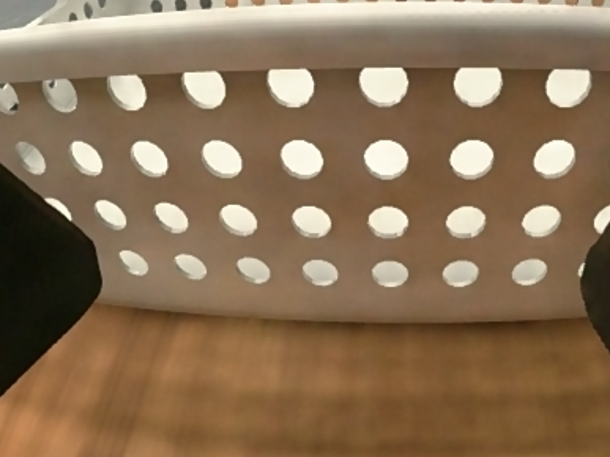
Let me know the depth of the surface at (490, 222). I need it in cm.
~10 cm
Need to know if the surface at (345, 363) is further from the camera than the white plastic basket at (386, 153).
No
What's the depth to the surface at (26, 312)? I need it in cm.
~8 cm
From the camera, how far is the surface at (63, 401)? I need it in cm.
~12 cm
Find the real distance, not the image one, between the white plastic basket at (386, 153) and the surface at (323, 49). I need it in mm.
~111 mm
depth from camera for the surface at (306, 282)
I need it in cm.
~12 cm
